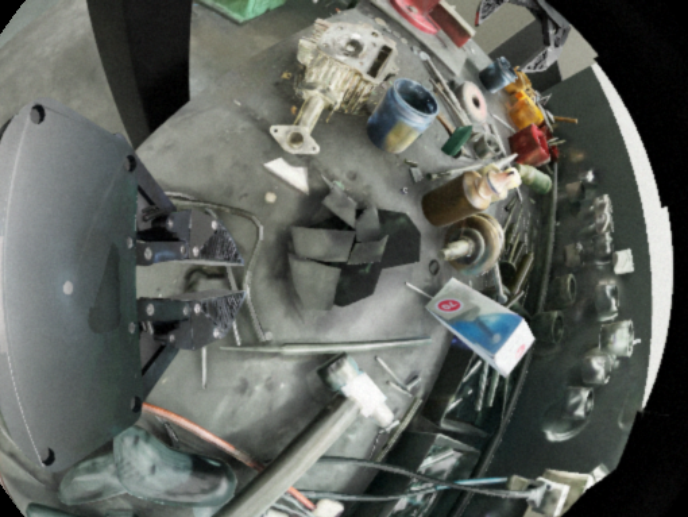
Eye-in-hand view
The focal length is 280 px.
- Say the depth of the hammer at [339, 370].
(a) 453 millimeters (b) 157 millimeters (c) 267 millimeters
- c
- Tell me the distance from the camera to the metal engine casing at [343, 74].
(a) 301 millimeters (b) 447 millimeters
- a
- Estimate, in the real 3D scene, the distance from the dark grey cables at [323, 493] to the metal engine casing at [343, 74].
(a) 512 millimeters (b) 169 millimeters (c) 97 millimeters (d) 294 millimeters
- a
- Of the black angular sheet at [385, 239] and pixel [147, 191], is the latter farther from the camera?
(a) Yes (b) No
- b
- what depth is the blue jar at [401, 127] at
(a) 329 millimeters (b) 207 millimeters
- a
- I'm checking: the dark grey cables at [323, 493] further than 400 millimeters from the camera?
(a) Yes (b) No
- b
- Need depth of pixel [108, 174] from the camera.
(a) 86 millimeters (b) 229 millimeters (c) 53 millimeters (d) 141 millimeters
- c
